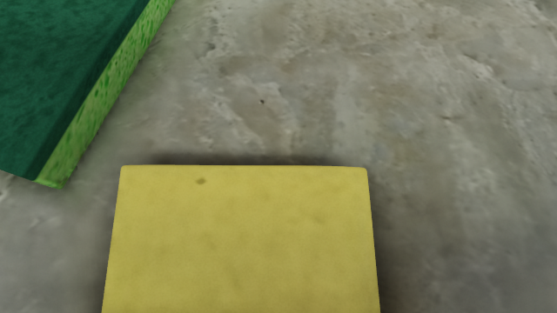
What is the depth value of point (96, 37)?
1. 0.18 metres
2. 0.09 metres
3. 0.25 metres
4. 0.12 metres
4

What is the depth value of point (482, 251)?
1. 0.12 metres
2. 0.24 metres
1

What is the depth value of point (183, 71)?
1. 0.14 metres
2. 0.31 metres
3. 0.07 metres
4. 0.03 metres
1

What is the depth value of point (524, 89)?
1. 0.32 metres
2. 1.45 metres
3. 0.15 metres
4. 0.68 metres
3

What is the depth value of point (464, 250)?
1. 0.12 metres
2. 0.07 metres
1

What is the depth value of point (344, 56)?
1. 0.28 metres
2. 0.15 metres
2

